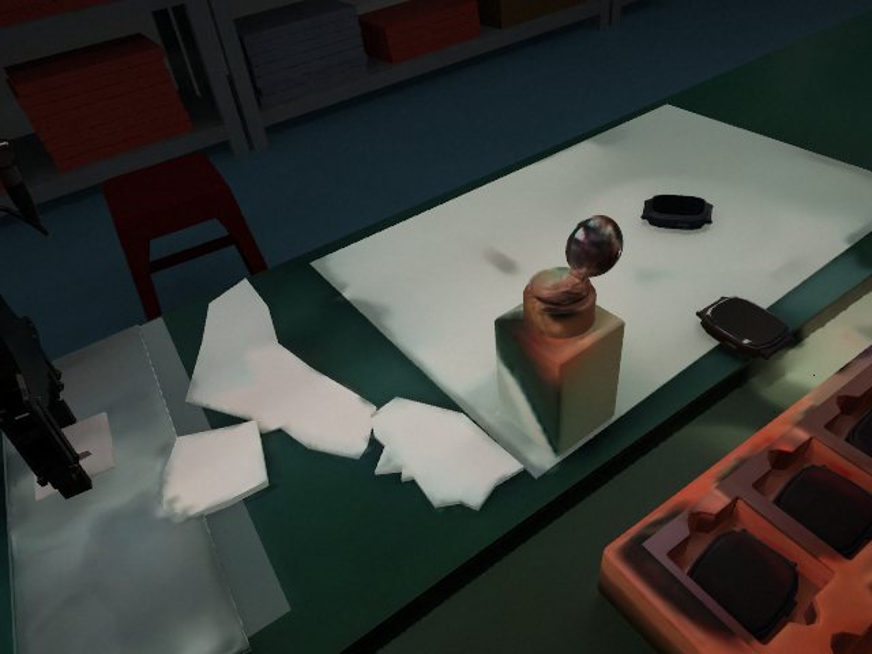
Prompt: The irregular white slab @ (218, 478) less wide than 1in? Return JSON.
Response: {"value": false}

